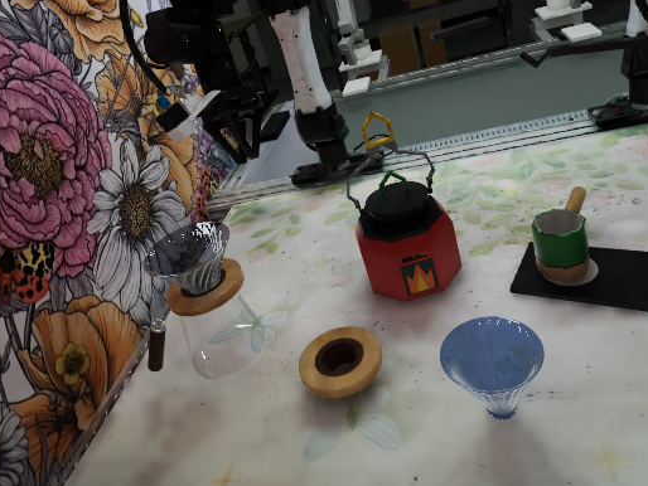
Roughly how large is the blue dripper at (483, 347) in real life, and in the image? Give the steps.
True span ≈ 9.1 cm
Endpoints: (459, 324), (526, 387)
Span in the image = √((526 − 459)² + (387 − 324)²) = 92 px
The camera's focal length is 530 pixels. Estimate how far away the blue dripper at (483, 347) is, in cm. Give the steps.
Distance = focal length × true span ÷ span in the image = 530 × 9.1 ÷ 92 = 52.4 cm
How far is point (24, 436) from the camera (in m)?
0.656
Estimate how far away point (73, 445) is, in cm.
72.7
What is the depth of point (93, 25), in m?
0.937
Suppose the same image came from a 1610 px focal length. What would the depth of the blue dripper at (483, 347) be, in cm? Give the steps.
Distance = focal length × true span ÷ span in the image = 1610 × 9.1 ÷ 92 = 159.2 cm
